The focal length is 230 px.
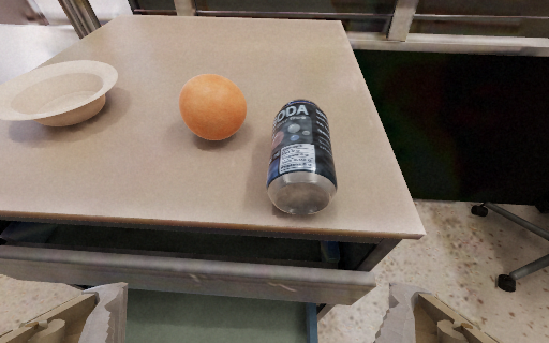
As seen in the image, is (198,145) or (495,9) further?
(495,9)

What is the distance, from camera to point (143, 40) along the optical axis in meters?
0.524

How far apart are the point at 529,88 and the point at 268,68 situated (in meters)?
0.899

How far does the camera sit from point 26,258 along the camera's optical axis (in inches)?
12.81

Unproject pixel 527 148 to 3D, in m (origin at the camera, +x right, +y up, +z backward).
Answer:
(1.032, 0.094, -0.933)

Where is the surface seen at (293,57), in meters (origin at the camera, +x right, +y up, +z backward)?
(0.039, 0.237, -0.474)

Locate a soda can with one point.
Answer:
(313, 165)

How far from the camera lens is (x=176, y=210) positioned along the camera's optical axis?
0.768 feet

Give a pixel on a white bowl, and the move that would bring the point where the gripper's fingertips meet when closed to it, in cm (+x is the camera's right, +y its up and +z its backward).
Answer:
(50, 102), offset (-33.6, 17.4, -23.6)

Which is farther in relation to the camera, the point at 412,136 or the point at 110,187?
the point at 412,136

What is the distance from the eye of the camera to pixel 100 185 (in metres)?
0.253

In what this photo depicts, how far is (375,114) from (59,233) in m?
0.604

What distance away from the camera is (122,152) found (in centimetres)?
28.7

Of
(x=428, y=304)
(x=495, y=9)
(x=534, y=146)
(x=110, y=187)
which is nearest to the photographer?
(x=428, y=304)

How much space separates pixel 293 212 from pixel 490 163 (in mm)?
1225

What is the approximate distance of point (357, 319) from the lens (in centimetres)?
87.4

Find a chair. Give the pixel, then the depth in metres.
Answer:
(527, 225), 1.028 metres

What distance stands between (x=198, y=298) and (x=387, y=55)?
0.874 m

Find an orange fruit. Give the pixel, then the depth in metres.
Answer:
(222, 108), 0.252 metres

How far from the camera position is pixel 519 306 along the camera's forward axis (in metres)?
0.911

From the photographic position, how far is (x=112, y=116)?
336 millimetres
